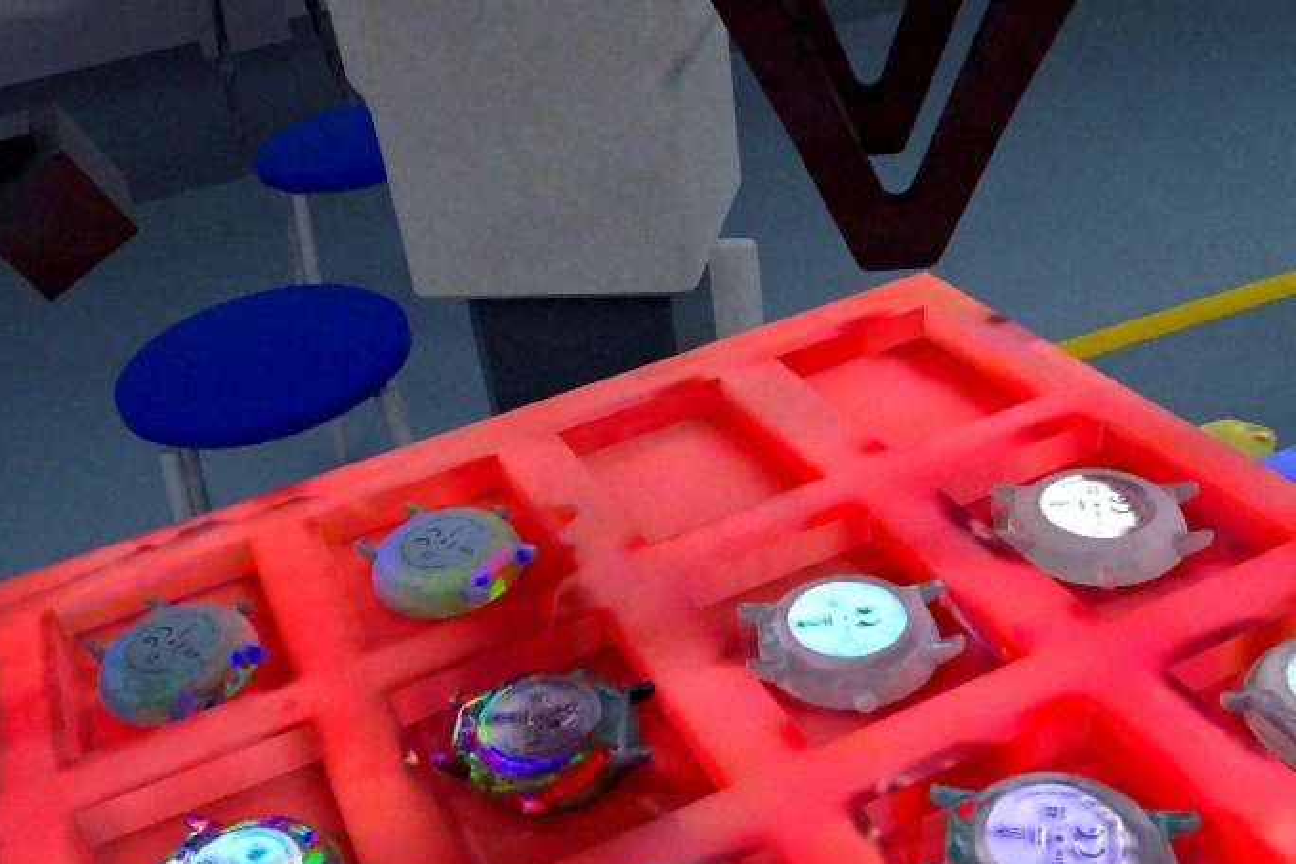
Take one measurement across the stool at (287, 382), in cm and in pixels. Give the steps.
True span: about 29.3 cm
Edge pixels: (135, 433), (411, 341)
Apparent span = sqrt((411 - 135)^2 + (433 - 341)^2) = 291 px
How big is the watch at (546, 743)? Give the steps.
True span: about 5.1 cm
Edge pixels: (433, 740), (650, 747)
Apparent span = sqrt((650 - 433)^2 + (747 - 740)^2) = 217 px
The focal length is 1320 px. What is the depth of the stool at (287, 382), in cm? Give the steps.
Depth = focal length * true span / apparent span = 1320 * 29.3 / 291 = 132.9 cm
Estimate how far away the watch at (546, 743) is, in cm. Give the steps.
Depth = focal length * true span / apparent span = 1320 * 5.1 / 217 = 31.0 cm
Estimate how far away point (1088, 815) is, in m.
0.257
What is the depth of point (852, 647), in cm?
30.7
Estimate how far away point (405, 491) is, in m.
0.395
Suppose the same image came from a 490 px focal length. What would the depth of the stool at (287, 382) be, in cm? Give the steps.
Depth = focal length * true span / apparent span = 490 * 29.3 / 291 = 49.3 cm
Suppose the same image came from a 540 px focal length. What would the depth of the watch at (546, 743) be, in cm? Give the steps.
Depth = focal length * true span / apparent span = 540 * 5.1 / 217 = 12.7 cm
